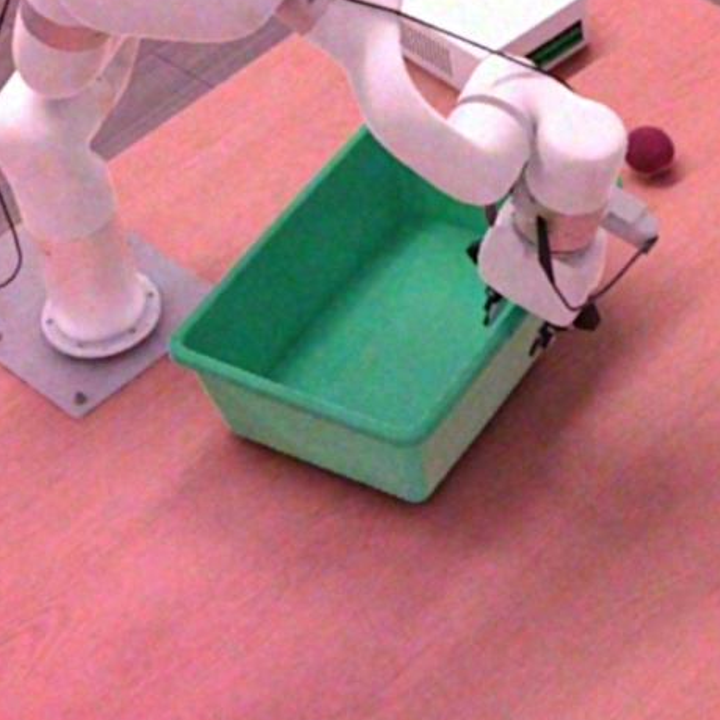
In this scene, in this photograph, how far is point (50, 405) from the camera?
94.96 inches

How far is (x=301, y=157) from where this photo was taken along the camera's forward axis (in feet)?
8.643

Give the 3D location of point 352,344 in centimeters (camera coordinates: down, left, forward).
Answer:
(-1.6, 0.8, 240.0)

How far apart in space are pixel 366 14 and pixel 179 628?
602 mm

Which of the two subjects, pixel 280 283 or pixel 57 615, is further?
pixel 280 283

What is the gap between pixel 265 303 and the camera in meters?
2.358

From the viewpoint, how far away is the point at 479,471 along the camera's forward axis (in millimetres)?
2262

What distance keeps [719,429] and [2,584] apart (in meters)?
0.707

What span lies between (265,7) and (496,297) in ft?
1.386

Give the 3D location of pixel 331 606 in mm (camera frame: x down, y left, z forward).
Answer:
(229, 26, 2170)

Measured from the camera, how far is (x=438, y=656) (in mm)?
2110

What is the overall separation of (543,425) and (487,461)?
7.0 centimetres

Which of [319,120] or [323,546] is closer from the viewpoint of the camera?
[323,546]

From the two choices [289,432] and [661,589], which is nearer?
[661,589]

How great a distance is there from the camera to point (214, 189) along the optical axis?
2.618m

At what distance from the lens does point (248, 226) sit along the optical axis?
2.564 meters

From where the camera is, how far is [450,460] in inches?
88.68
